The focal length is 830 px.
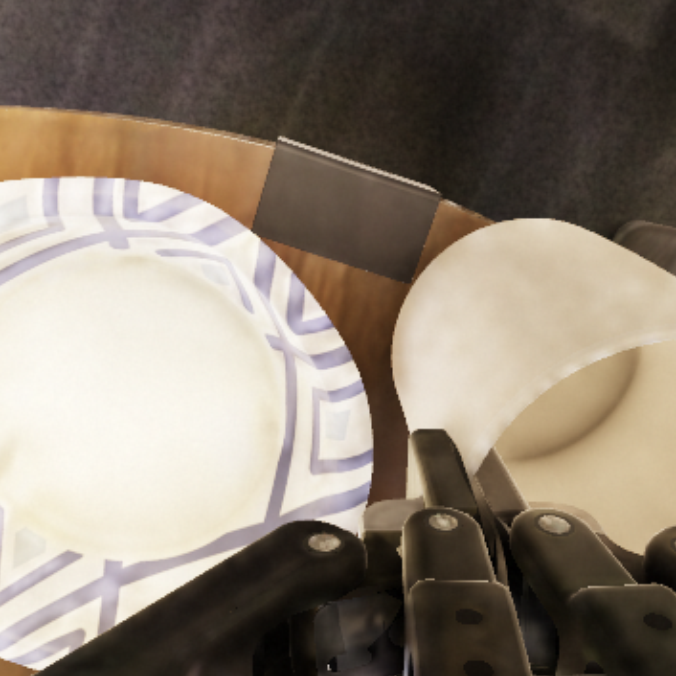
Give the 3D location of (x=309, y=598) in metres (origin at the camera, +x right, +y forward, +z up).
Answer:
(-0.004, 0.108, -0.034)

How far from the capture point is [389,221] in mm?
247

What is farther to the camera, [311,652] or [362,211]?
[362,211]

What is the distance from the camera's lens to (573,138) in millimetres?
1310

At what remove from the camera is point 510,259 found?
0.645 feet

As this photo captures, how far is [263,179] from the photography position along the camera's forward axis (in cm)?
24.4

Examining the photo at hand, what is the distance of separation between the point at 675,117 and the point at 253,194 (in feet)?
4.043

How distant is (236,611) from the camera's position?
0.326 feet

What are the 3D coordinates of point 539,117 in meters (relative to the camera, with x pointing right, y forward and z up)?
(0.310, 1.299, 0.339)

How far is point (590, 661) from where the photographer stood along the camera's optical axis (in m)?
0.097

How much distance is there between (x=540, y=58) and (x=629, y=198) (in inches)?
10.29

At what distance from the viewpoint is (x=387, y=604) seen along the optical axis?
0.382 feet

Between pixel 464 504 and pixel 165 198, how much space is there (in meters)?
0.116

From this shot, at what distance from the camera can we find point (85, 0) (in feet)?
4.022

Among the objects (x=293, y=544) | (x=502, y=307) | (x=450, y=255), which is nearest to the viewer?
(x=293, y=544)

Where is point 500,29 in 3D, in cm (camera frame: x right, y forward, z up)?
(24.3, 126.2, 46.0)

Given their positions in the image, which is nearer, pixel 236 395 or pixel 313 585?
pixel 313 585

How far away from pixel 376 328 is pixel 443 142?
3.599 ft

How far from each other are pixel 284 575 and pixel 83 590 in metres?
0.175

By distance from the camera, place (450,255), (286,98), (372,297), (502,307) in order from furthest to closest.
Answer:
1. (286,98)
2. (372,297)
3. (450,255)
4. (502,307)

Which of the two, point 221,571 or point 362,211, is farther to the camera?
point 362,211

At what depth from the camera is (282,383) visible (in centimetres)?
25.4

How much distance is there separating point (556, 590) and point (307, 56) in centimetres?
124.0
